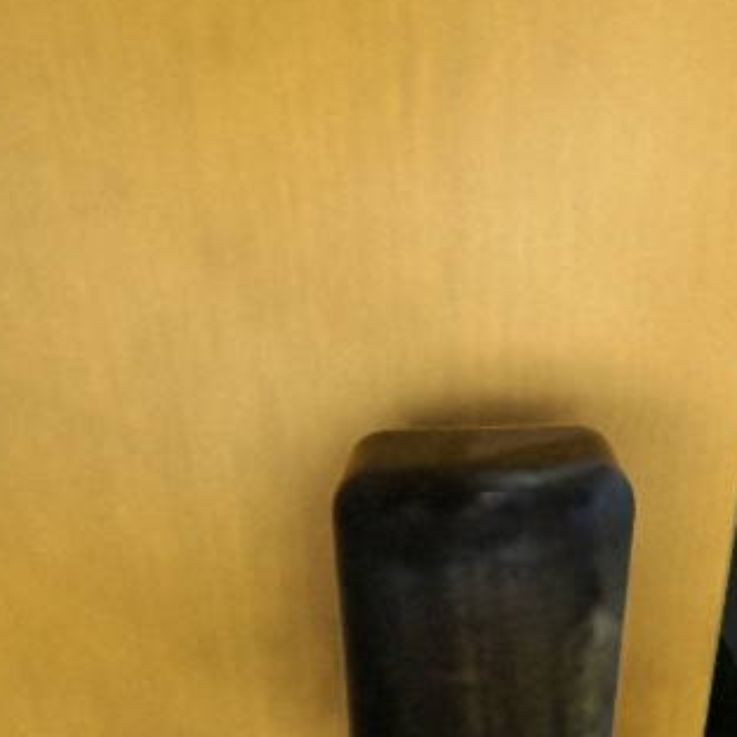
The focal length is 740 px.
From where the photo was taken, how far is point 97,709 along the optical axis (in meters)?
0.16

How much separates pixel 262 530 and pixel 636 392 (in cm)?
7.4

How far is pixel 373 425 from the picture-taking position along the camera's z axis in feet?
0.44

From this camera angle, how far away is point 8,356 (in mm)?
137

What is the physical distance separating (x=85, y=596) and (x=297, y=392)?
0.06 m

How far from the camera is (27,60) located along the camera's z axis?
12.1 centimetres

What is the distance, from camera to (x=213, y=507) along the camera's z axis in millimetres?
142

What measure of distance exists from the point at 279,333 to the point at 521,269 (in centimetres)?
4.2

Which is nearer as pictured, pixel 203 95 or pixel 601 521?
pixel 601 521

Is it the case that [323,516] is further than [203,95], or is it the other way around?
[323,516]

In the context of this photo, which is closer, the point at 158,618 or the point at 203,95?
the point at 203,95

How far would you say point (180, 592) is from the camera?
0.488 feet

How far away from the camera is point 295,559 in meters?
0.14

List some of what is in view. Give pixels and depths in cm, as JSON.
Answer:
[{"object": "long black box", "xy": [519, 641], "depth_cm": 10.4}]

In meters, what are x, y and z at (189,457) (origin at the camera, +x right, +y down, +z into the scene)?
(-0.032, 0.017, 0.139)

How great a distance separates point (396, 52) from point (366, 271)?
1.28 inches

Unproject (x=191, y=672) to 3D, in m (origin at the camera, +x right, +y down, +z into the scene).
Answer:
(-0.036, 0.063, 0.155)

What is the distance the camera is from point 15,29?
0.12 metres
